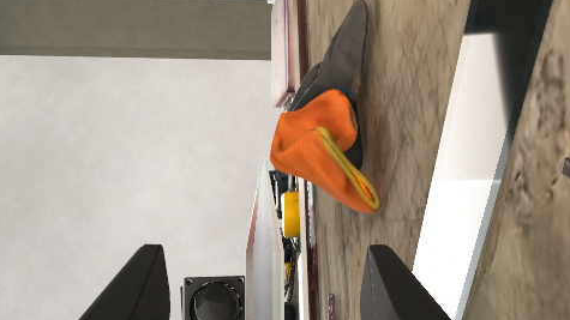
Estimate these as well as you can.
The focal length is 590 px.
Point 330,160 sits on which side of the fingers, left or right? Reply in plain English. It's right for point 330,160.
What advance is still needed to bring the fingertips level with the long dark flat strip at 467,144? Reply in plain English. Close to 7 inches.
Are the gripper fingertips closer than 4 inches to point 534,287? Reply YES or NO. NO
Which way should I jog the tool to line it up with the long dark flat strip at 467,144, left or right? Reply in plain English. Right, as far as I can tell.
